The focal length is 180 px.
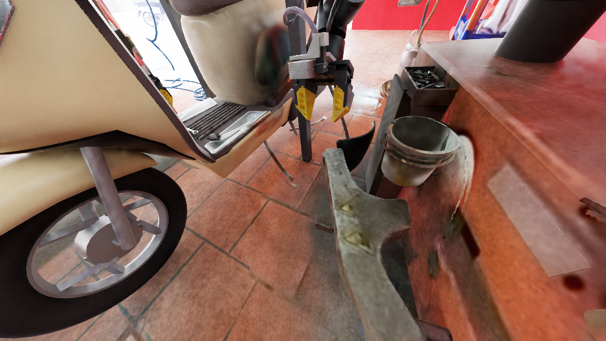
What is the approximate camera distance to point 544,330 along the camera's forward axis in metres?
0.206

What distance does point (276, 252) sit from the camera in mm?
691

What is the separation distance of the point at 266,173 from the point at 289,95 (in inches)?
16.91

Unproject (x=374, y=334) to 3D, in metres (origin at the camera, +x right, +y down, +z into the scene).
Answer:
(0.108, 0.245, 0.262)

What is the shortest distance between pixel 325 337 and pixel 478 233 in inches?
19.70

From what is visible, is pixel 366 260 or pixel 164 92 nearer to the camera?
pixel 366 260

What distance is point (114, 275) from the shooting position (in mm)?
558

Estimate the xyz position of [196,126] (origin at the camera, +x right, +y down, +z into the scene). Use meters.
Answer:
(-0.435, -0.178, 0.717)

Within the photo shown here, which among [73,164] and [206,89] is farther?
[206,89]

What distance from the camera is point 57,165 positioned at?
0.370 m

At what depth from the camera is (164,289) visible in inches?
24.94

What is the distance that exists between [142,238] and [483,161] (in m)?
1.179

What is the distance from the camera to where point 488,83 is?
342mm

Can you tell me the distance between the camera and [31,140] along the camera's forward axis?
0.319 m

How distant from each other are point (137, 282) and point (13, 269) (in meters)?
0.291

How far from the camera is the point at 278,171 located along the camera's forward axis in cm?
98.2

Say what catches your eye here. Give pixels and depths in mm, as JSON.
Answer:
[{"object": "bucket", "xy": [411, 141], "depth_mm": 427}]

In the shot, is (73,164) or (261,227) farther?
(261,227)
